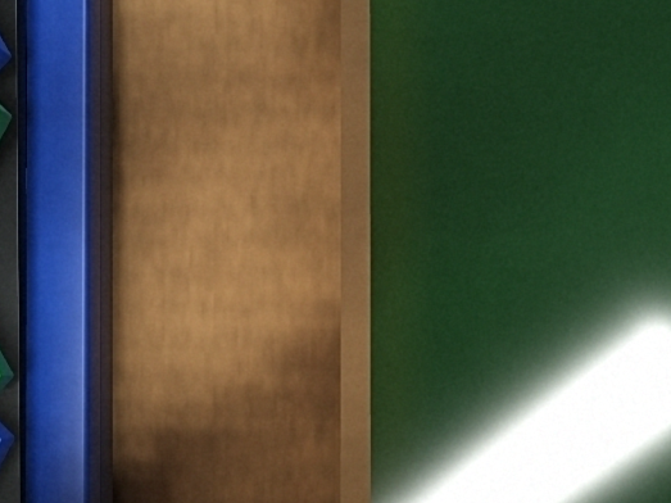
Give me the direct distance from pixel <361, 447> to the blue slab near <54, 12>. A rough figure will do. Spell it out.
eleven centimetres

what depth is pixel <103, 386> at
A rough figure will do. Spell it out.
twenty centimetres

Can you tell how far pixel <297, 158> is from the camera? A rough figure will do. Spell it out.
twenty-one centimetres

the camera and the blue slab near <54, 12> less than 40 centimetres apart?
yes

